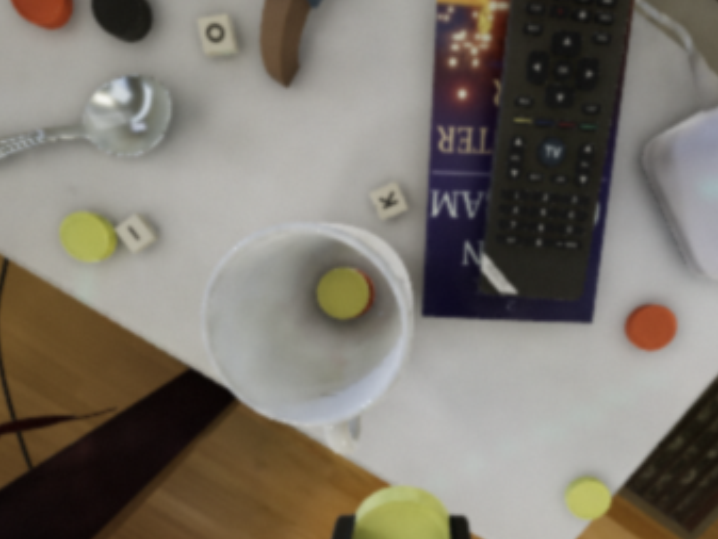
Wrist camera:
Of the white mug seen at (263, 284) and the yellow token seen at (397, 529), the lower depth value goes to the yellow token.
Point (397, 393) sits deeper in the scene than the black remote seen at (546, 77), by 91 millimeters.
The scene depth at point (593, 150) is 141 millimeters.
The metal utensil seen at (120, 113) has a depth from the camera of 241 millimeters.
